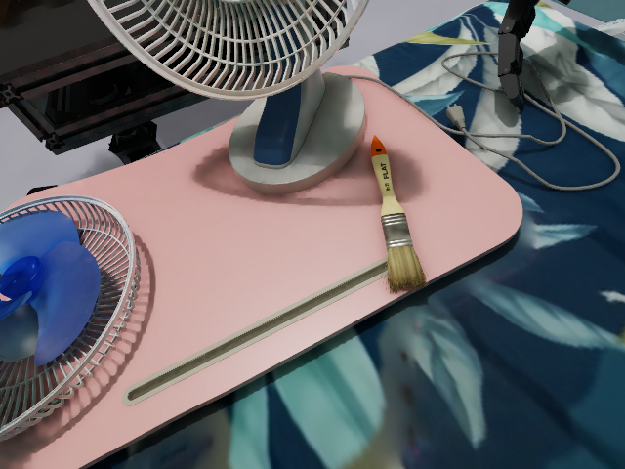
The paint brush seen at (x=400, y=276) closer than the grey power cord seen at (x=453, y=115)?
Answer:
Yes
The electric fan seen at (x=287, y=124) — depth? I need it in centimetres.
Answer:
About 42.6 cm from the camera.
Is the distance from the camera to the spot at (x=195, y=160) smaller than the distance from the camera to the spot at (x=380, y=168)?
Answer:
No
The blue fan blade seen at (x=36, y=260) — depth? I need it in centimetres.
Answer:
It's 38.5 cm away.
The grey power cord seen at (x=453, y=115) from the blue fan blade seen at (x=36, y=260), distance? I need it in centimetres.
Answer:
They're about 51.4 cm apart.
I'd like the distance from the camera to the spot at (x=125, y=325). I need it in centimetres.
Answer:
Estimated at 35.4 cm.
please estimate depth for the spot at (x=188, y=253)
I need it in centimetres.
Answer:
Close to 40.9 cm.
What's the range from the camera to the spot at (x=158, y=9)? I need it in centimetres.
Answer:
Its depth is about 34.7 cm.
